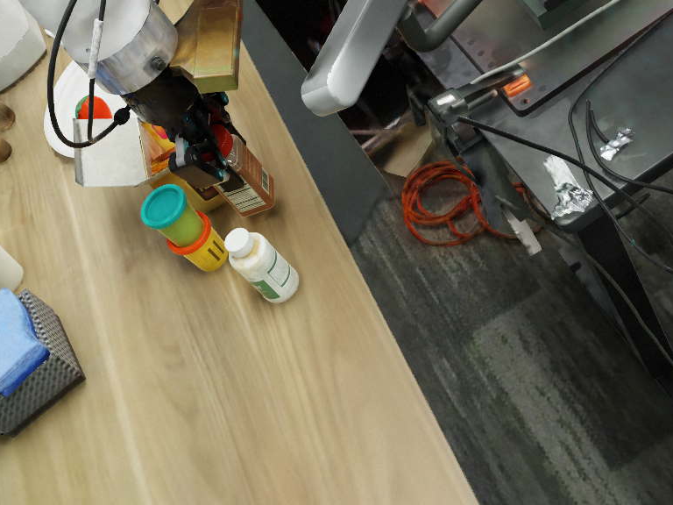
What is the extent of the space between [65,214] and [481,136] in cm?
51.7

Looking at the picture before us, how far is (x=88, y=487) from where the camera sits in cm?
109.3

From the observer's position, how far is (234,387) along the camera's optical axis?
1.076 m

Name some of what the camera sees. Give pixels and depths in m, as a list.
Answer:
- red lid spice jar [248, 198]: 1.132 m
- patterned box [30, 393]: 1.141 m
- blue kitchen sponge [18, 348]: 1.117 m
- pill bottle [258, 273]: 1.059 m

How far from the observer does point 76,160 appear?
3.822 ft

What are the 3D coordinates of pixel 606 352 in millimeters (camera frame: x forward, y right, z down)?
(2089, 519, 193)

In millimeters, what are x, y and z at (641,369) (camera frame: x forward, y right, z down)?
(2040, 573, 219)

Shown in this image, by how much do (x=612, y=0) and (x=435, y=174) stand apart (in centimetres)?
125.2

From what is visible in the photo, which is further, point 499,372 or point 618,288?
point 499,372

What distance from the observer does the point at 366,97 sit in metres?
2.539

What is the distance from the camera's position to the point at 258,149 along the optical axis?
1.238 metres

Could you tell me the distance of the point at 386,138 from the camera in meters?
2.634

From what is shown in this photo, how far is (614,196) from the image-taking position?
1134mm

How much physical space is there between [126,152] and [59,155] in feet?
0.798

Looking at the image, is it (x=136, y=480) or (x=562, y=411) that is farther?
(x=562, y=411)

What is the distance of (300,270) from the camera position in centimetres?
111.6

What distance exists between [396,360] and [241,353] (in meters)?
0.175

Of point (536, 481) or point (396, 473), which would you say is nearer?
point (396, 473)
